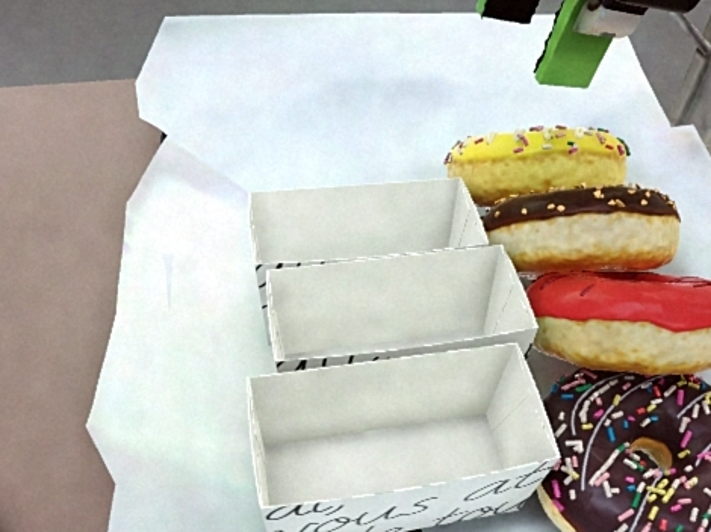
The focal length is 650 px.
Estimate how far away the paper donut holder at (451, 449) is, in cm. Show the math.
Actual size ≈ 12.3 cm
Edge pixels: (254, 467), (546, 413)
Size in pixels = √((546 − 254)² + (467 − 413)²) = 297 px
Distance = focal length × actual size ÷ size in pixels = 650 × 12.3 ÷ 297 = 26.9 cm
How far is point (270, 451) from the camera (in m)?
0.284
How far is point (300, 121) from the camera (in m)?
0.413
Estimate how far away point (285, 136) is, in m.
0.410
